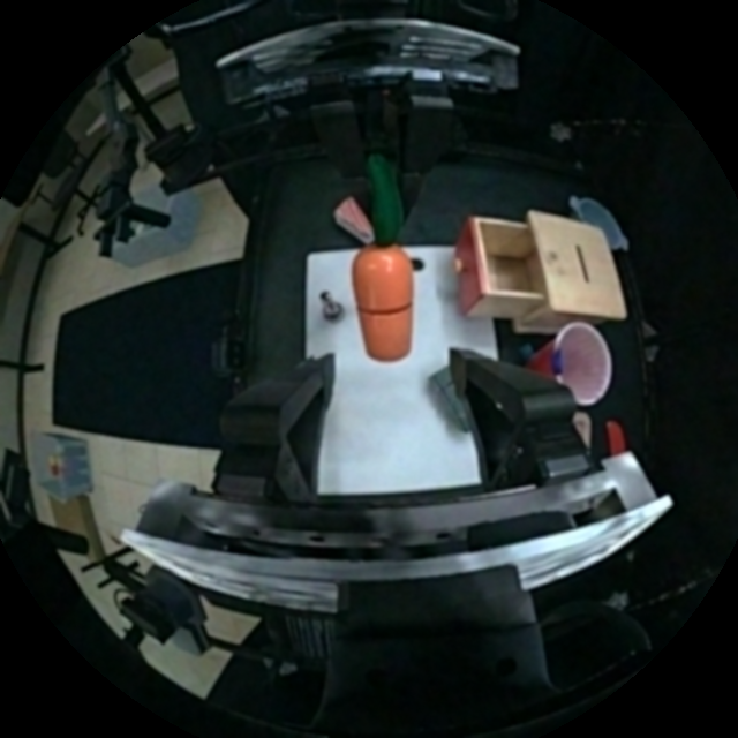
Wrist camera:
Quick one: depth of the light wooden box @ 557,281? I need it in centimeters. 28.0 cm
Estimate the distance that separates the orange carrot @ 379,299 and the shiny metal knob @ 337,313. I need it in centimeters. 21.8 cm
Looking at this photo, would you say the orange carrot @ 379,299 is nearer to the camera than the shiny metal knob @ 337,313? yes
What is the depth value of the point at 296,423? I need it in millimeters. 119 mm
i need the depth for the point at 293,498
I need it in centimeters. 7.9 cm
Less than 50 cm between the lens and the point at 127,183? yes
